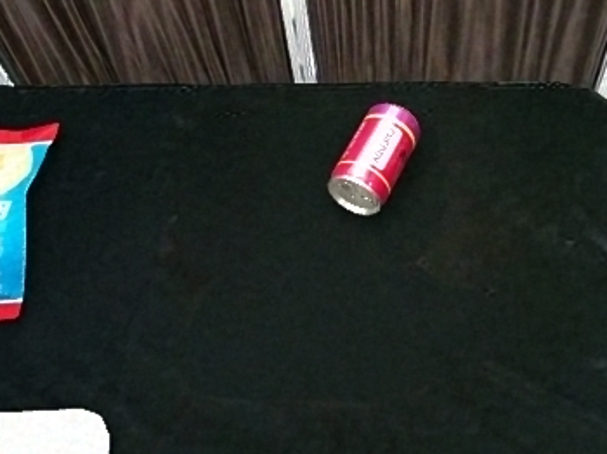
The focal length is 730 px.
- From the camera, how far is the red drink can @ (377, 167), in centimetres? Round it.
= 60
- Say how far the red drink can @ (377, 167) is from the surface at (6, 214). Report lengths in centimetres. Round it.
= 33
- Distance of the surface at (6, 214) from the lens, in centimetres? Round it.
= 65
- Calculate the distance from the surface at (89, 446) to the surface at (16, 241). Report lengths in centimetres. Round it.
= 20
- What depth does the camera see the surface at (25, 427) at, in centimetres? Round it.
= 55
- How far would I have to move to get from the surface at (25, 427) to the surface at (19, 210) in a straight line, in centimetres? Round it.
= 20
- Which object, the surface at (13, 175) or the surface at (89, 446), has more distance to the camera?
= surface at (13, 175)
